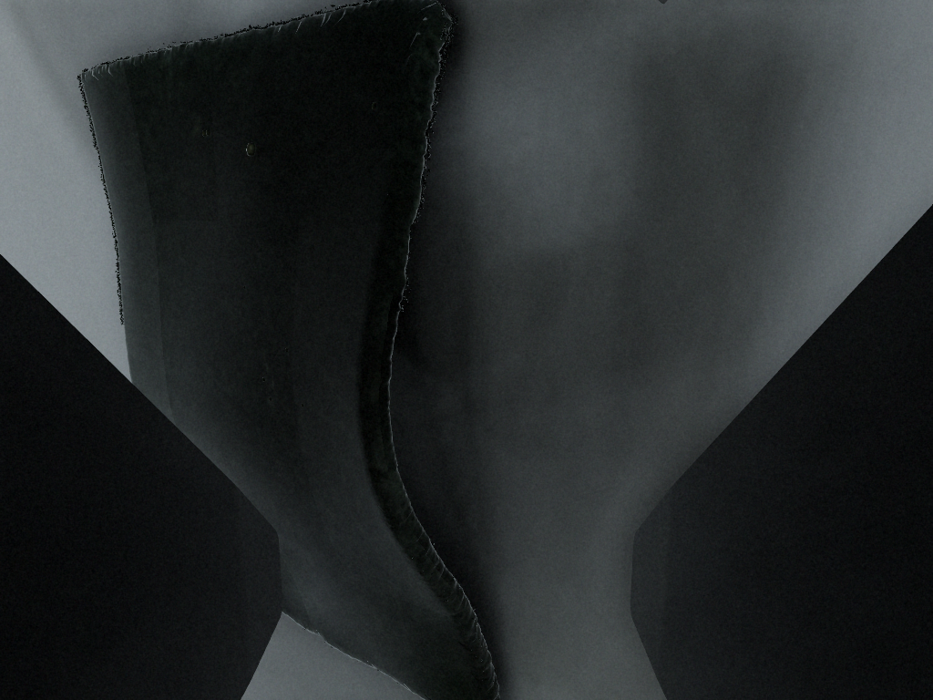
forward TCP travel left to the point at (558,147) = 0.02 m.
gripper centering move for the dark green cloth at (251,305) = Left: 0.04 m and up: 0.03 m.
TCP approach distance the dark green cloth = 0.05 m.
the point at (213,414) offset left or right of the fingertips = Left: 0.06 m.
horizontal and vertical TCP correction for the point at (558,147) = Right: 0.02 m and up: 0.06 m.
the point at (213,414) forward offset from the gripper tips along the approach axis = 0.06 m.
